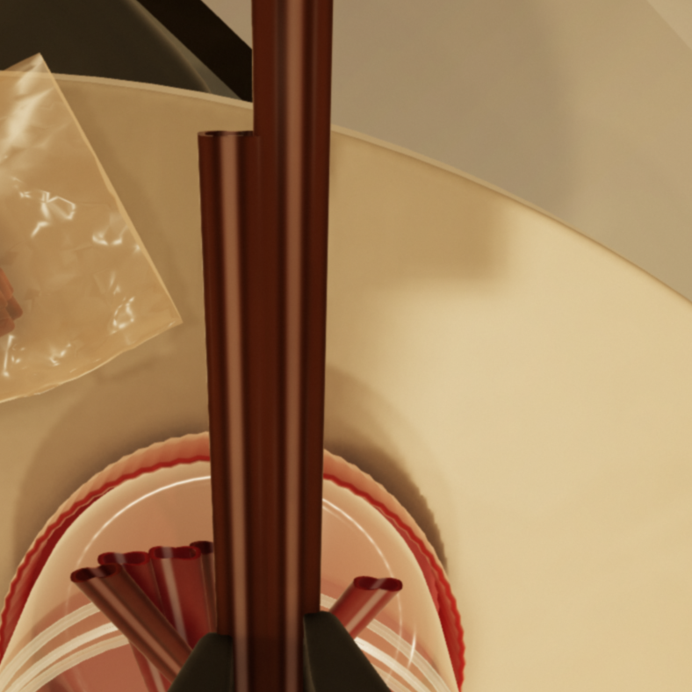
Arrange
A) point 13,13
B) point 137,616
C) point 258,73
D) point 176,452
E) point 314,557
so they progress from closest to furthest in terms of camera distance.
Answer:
point 258,73, point 314,557, point 137,616, point 176,452, point 13,13

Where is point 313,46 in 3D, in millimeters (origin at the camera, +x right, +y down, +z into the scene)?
(-2, -22, 83)

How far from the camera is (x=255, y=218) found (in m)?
0.088

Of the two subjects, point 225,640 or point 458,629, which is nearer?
point 225,640

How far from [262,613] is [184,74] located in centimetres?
40.8

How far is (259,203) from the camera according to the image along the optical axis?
8.8 cm

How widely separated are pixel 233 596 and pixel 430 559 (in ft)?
0.331

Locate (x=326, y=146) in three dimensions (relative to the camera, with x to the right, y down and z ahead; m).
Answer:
(-0.002, -0.016, 0.086)

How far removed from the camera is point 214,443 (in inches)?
3.84

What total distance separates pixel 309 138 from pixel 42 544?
13.5cm

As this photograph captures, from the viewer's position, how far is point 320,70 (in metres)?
0.083

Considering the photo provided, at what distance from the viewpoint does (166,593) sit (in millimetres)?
131

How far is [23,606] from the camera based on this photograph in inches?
8.33

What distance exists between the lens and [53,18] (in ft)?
1.508

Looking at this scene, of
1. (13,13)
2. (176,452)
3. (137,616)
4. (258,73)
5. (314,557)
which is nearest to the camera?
(258,73)

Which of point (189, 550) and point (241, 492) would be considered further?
point (189, 550)

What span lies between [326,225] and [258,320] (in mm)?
10

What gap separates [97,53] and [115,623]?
14.94 inches

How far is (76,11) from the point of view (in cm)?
46.1

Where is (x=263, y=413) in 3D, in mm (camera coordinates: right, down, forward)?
(-7, 6, 96)

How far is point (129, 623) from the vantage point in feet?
0.429

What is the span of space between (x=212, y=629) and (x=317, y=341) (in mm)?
66

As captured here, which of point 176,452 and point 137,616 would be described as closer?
point 137,616
